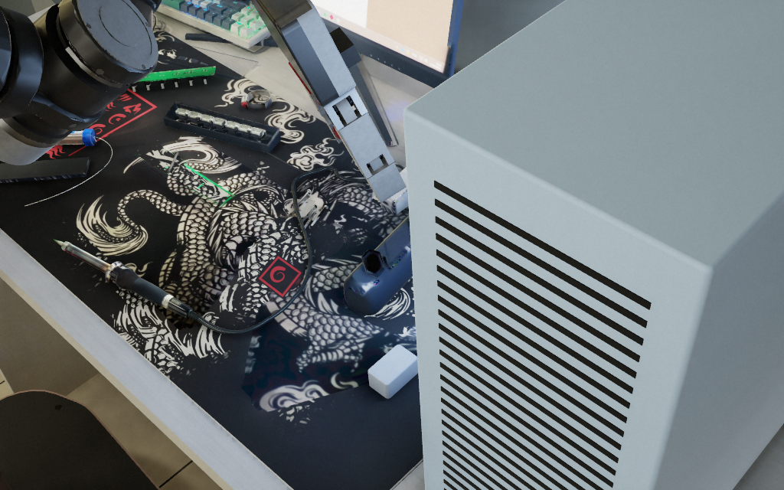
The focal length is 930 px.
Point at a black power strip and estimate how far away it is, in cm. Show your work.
Position in the image: (367, 294)
Endpoints: (370, 249), (405, 283)
Size in the image = √((405 − 370)² + (283 − 249)²) = 49 px
True size ≈ 5.4 cm
Distance = focal length × true size ÷ size in the image = 930 × 5.4 ÷ 49 = 102.5 cm
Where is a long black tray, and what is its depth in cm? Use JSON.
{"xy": [239, 135], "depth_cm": 121.2}
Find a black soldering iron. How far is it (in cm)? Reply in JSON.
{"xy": [116, 275], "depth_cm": 101.4}
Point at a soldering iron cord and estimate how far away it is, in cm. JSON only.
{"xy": [272, 317], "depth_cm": 97.9}
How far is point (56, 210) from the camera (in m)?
1.130
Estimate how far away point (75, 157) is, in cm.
120.3
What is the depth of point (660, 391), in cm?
49.3
